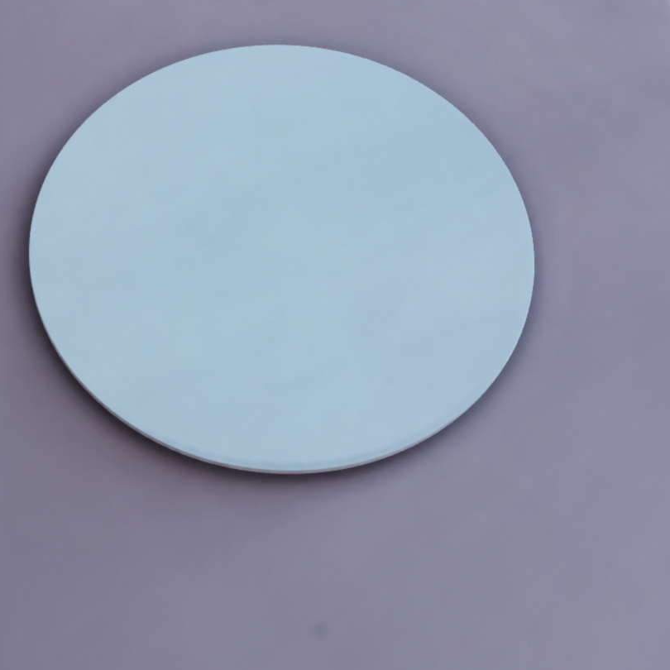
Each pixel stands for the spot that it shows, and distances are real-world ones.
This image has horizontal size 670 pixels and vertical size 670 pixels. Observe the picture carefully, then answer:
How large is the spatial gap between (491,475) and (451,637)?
31 mm

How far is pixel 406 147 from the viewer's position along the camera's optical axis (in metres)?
0.476

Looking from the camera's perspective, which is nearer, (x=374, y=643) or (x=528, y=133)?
(x=374, y=643)

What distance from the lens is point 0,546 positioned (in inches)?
17.11

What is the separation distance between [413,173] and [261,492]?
6.9 centimetres

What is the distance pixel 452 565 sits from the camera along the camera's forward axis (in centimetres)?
43.7

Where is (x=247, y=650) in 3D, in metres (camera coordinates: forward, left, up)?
(0.427, 0.014, -0.051)

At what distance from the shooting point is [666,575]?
0.438 metres

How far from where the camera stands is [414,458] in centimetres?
44.7

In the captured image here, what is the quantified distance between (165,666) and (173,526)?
2.5 centimetres

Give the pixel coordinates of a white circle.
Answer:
(387,228)

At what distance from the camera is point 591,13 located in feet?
1.636

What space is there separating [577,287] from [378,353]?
4.0 cm

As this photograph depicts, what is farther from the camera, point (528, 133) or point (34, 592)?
point (528, 133)

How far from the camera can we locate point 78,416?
448 millimetres

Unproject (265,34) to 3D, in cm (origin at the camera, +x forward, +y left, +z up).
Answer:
(49.2, 1.3, 5.6)

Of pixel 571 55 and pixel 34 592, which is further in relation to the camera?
pixel 571 55

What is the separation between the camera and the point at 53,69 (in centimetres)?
48.6
